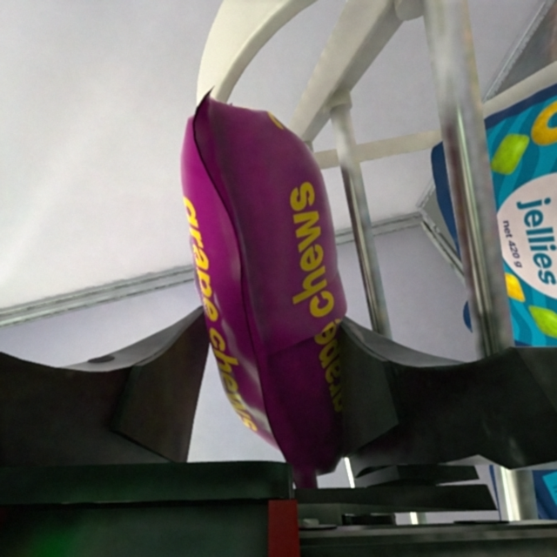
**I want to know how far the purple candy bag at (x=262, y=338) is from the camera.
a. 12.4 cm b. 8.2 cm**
b

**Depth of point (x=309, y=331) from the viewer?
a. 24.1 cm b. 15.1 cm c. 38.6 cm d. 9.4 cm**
d

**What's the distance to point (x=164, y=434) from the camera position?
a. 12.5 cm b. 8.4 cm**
b

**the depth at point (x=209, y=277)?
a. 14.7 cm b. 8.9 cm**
b

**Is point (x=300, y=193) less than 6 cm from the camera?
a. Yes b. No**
b

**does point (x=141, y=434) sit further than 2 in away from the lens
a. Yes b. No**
a

